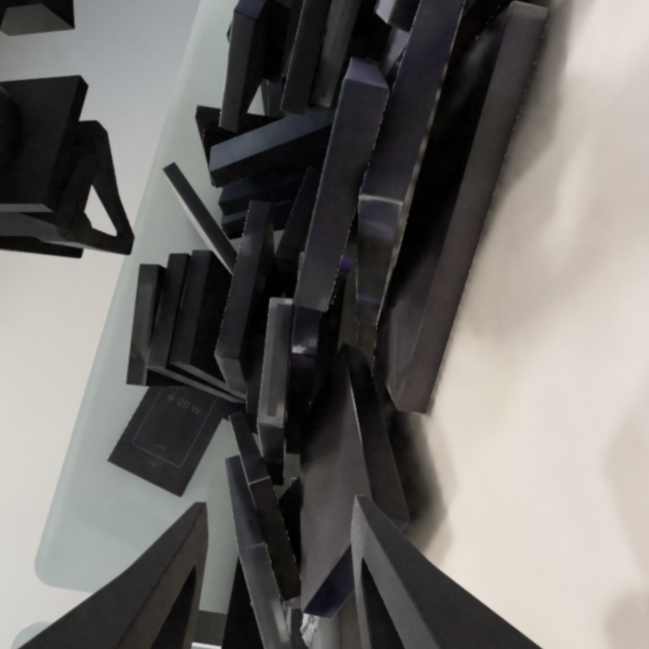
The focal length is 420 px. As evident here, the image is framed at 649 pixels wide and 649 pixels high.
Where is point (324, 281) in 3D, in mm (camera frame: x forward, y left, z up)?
(199, 1, 19)

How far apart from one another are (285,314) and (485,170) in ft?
0.489

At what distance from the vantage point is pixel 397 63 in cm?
25.3

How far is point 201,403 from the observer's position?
486 mm

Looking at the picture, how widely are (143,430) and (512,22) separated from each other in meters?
0.469

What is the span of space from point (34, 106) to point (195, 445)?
368mm

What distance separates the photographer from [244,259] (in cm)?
34.1

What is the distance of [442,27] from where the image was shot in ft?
0.601

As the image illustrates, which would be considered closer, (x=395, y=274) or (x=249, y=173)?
(x=395, y=274)

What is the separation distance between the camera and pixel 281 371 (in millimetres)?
271

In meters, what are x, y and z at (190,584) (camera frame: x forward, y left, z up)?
(0.091, 0.031, -0.060)

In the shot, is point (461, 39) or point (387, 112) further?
point (461, 39)

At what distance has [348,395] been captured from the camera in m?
0.259

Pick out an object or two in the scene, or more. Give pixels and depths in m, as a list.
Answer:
- flat black box (343, 183): 0.176 m

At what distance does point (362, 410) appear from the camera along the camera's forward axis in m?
0.241

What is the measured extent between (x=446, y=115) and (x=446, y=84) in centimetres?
2.7

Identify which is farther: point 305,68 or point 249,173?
point 249,173

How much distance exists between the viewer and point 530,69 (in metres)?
0.194
